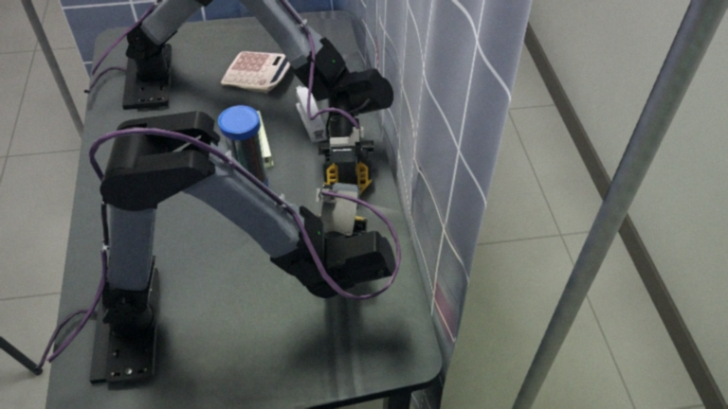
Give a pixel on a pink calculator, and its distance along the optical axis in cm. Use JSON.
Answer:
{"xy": [264, 71], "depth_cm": 146.4}

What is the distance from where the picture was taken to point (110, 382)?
1.001 m

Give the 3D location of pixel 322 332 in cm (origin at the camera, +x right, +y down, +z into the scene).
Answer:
(-6.6, 20.6, 107.8)

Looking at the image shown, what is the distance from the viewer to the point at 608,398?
1794 millimetres

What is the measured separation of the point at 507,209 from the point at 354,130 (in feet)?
3.821

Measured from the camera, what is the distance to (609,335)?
1915 mm

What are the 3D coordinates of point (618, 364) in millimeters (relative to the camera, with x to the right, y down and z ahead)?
(703, 441, 1859)

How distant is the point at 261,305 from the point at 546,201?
4.528 ft

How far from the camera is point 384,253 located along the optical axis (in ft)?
3.070

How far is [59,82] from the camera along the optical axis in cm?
179.5

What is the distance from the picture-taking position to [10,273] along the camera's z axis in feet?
6.653

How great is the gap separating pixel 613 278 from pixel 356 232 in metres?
1.274

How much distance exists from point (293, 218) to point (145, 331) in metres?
0.348

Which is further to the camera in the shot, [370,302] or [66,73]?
[66,73]

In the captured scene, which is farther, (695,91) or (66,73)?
(66,73)

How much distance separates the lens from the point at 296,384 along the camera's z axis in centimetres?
102.0

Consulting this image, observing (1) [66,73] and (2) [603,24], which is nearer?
(2) [603,24]

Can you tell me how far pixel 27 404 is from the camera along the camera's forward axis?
1.763 meters
